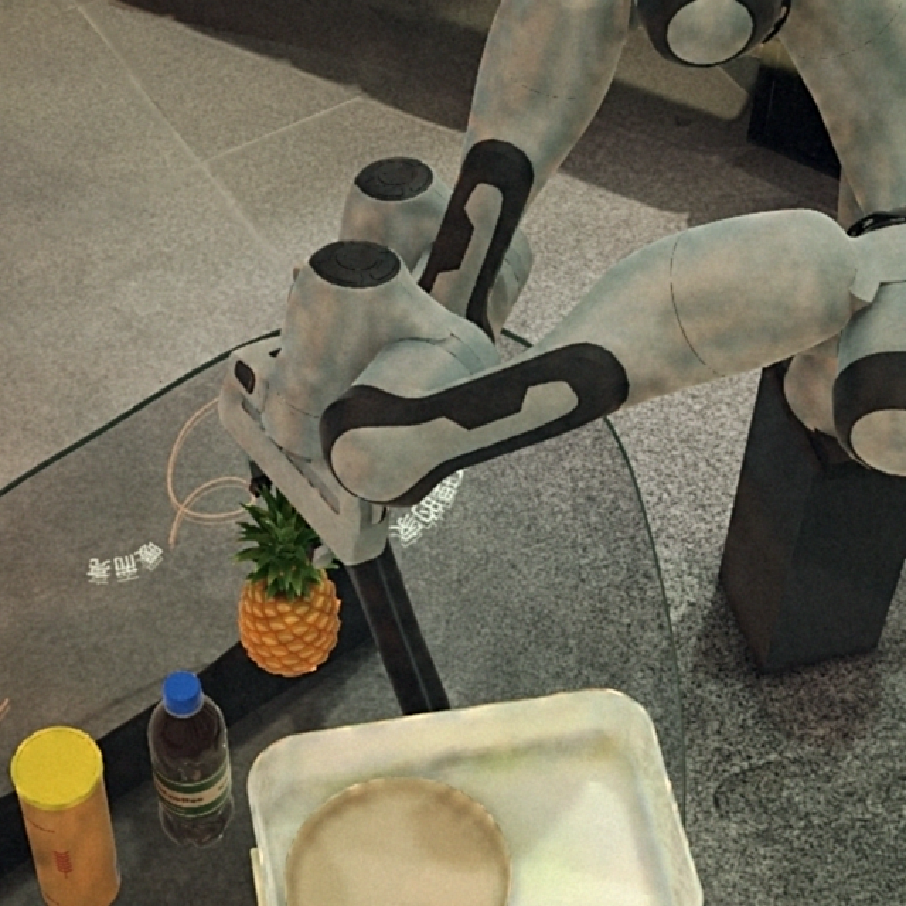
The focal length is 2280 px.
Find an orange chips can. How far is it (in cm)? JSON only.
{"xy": [46, 786], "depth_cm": 178.3}
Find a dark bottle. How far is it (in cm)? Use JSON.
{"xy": [203, 748], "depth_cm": 184.3}
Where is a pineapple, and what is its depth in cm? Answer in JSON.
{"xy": [300, 624], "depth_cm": 201.1}
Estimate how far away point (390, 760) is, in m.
2.012
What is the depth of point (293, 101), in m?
3.099
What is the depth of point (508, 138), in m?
1.898
